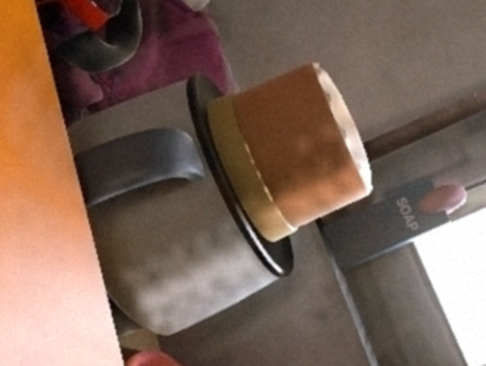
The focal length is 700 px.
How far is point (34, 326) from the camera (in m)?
0.325
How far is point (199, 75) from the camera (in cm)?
52.8
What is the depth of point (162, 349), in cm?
66.8
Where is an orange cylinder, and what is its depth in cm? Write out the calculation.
Pixel: (312, 146)
Edge pixels: (274, 78), (334, 210)
Size in pixels = sqrt((334 - 274)^2 + (210 - 78)^2) = 145 px
Real size ≈ 10.5 cm
Depth = focal length * real size / size in pixels = 700 * 10.5 / 145 = 50.7 cm
